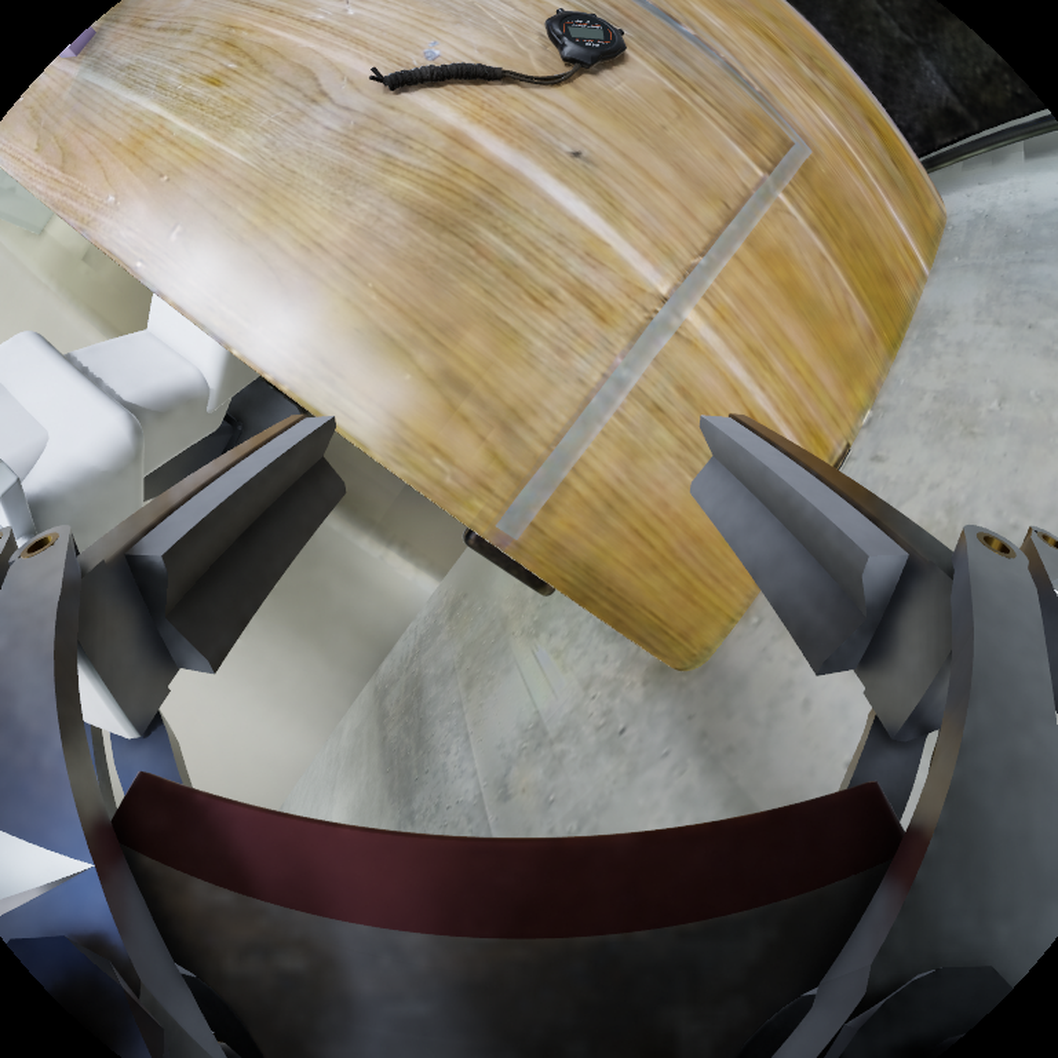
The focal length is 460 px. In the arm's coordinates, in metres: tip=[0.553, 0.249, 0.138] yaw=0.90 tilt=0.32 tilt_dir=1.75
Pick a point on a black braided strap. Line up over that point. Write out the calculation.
Black braided strap: pixel (426, 76)
Going straight down, the gripper lands at: (461, 421)
Offset right in the picture ≈ -0.030 m
Offset up in the picture ≈ 0.255 m
Picture right, in the arm's axes = (cos(yaw), sin(yaw)) = (cos(0.90), sin(0.90)) = (0.622, 0.783)
Picture up, in the arm's axes = (-sin(yaw), cos(yaw)) = (-0.783, 0.622)
Move = offset right * picture right + offset up * picture up = -0.030 * (0.622, 0.783) + 0.255 * (-0.783, 0.622) = (-0.218, 0.135) m
Goal = tip + move = (0.553, 0.249) + (-0.218, 0.135) = (0.335, 0.384) m
Length of the move = sqrt((-0.218)^2 + 0.135^2) = 0.256 m
Already lined up (within 0.02 m)? 0.256 >= 0.02, so no
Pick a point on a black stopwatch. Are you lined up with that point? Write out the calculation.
Black stopwatch: pixel (571, 30)
Going straight down, the gripper lands at: (461, 421)
Offset right in the picture ≈ 0.074 m
Offset up in the picture ≈ 0.324 m
Picture right, in the arm's axes = (cos(yaw), sin(yaw)) = (cos(0.90), sin(0.90)) = (0.622, 0.783)
Picture up, in the arm's axes = (-sin(yaw), cos(yaw)) = (-0.783, 0.622)
Move = offset right * picture right + offset up * picture up = 0.074 * (0.622, 0.783) + 0.324 * (-0.783, 0.622) = (-0.208, 0.259) m
Goal = tip + move = (0.553, 0.249) + (-0.208, 0.259) = (0.345, 0.508) m
Length of the move = sqrt((-0.208)^2 + 0.259^2) = 0.332 m
Lined up (within 0.02 m)? 0.332 >= 0.02, so no
